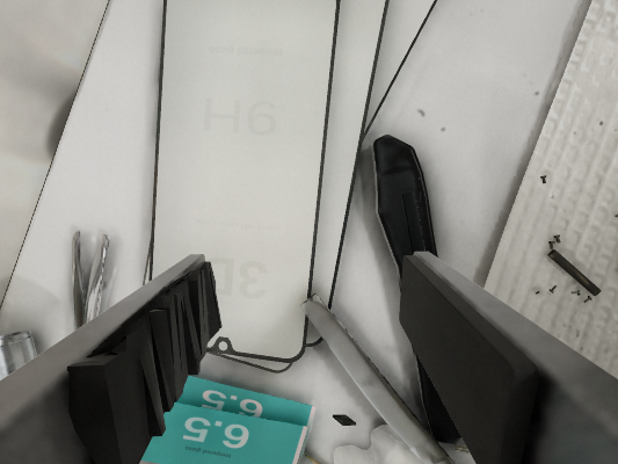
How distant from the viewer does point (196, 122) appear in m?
0.133

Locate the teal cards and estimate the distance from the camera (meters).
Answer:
(278, 447), 0.133 meters

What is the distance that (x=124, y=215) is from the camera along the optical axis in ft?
0.486

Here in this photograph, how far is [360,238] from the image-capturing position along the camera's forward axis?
0.446 feet

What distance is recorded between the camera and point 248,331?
5.18 inches

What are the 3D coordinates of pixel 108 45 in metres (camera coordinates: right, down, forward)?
(-0.090, -0.082, 0.148)

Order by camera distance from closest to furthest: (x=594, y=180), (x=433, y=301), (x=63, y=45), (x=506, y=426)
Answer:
(x=506, y=426) < (x=433, y=301) < (x=594, y=180) < (x=63, y=45)

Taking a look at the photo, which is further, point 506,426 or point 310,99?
point 310,99

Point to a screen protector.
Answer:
(364, 28)

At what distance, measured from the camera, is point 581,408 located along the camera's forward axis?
30 mm

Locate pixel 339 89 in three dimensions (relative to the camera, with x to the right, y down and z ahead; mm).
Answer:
(12, -55, 129)

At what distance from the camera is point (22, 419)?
0.030 meters

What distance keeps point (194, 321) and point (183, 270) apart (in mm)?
12

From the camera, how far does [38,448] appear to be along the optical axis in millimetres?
32

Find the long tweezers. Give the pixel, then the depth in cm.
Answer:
(394, 408), 12.3 cm

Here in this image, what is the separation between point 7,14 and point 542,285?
0.739 feet

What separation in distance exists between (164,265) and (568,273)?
16.3 cm

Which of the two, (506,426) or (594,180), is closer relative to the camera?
(506,426)

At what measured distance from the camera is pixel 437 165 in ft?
0.433

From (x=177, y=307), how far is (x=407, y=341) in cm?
10.5
